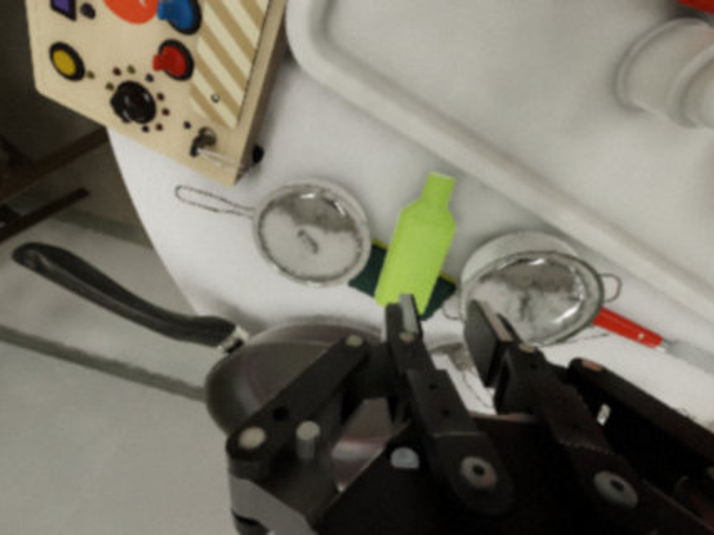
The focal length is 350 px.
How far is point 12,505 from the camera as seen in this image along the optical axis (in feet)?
2.127

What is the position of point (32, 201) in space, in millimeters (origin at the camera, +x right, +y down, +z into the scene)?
(-1193, -242, 1250)

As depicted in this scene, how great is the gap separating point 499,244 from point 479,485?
0.772ft

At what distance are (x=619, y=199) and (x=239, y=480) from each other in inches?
11.36

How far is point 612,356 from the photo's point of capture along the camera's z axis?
1.157 ft

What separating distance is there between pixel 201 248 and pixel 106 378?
767 mm

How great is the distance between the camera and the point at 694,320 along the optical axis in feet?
1.027

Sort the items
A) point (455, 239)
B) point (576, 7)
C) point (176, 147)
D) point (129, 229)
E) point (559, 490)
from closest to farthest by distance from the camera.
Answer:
point (559, 490)
point (576, 7)
point (176, 147)
point (455, 239)
point (129, 229)

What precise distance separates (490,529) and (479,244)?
25.5cm

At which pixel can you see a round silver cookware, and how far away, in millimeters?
[305, 223], 275 millimeters

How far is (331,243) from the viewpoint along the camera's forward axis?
0.928 ft

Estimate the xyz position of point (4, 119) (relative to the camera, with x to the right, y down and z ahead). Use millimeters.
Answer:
(-1144, -479, 1099)

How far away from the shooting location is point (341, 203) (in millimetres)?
262

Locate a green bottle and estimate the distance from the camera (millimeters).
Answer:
(417,263), 271 millimeters

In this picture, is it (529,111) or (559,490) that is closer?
(559,490)

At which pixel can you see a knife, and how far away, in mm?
(683, 350), 328 mm

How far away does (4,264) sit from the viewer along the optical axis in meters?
1.030

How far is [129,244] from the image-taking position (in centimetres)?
122.7

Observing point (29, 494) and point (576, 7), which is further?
point (29, 494)

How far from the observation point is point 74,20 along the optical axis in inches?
8.20
